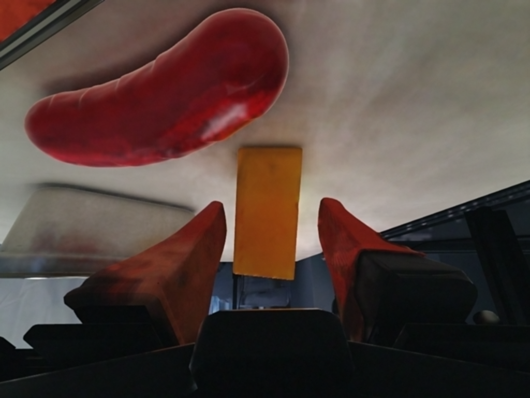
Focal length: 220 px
Does the spot at pixel x=513, y=147 lie left or right of the jaws?
Answer:
right
Does the spot at pixel x=15, y=225 lie left or right of the jaws?
Answer:
left
Does the spot at pixel x=500, y=292 lie left or right of the jaws?
Answer:
right
Determine if the end effector, advanced 40mm along its pointing direction, would still be short of the spot at pixel x=513, y=147.
Answer:
no
Project the fingertip-to-spot at pixel x=500, y=292 vector onto the approach axis: how long is it? Report lengths in millimeters.
Answer:
72
How far in front of the tool tip does the spot at pixel x=15, y=225 sit along the gripper's axis, ignoring sideways offset? Report lengths in millimeters.
Answer:
10
